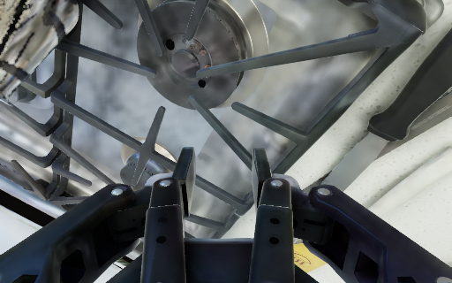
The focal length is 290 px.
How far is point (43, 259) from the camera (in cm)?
8.2
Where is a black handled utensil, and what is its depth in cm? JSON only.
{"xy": [400, 120], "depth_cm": 25.3}
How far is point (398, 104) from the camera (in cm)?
24.8
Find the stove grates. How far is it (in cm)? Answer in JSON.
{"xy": [399, 31], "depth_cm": 19.0}
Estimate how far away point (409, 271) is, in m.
0.078
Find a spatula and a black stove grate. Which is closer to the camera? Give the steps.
Spatula: pixel (444, 162), depth ≈ 27.3 cm
Black stove grate: pixel (41, 187), depth ≈ 49.4 cm
Compare the depths: 27.3 < 49.4
Closer: spatula
